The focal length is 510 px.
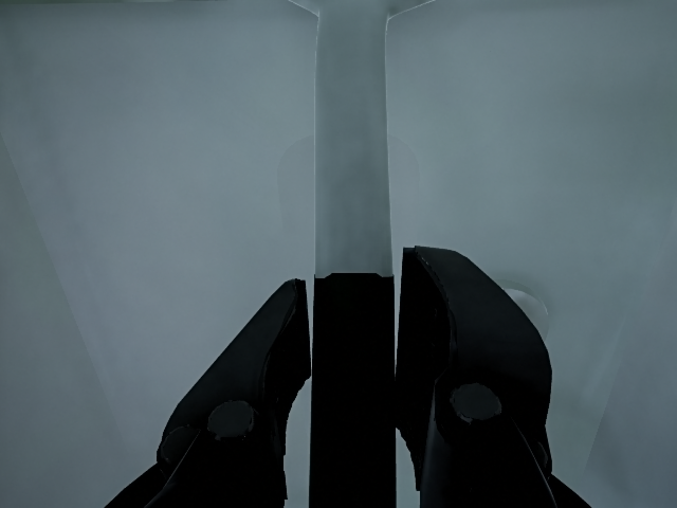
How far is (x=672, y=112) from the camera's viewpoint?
0.189 metres

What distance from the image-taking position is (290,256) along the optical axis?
237 mm

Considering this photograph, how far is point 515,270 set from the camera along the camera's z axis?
235mm

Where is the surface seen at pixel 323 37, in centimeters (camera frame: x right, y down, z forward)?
(-0.4, -5.8, 13.7)

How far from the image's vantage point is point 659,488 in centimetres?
23.6

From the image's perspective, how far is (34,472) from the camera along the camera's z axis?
223 mm

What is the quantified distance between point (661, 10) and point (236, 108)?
0.512 feet

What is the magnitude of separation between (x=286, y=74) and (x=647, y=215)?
15.7cm

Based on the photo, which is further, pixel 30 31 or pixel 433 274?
pixel 30 31

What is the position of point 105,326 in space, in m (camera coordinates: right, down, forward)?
(-0.113, 0.035, 0.247)

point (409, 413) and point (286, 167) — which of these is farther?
point (286, 167)

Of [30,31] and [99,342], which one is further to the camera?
[99,342]

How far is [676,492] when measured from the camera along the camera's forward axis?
8.84 inches

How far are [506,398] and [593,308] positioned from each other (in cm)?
17.7

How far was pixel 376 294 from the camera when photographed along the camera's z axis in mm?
123

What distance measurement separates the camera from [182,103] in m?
0.198

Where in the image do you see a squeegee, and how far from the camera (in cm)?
(362, 446), 11.8 cm

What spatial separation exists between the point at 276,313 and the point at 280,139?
0.366ft
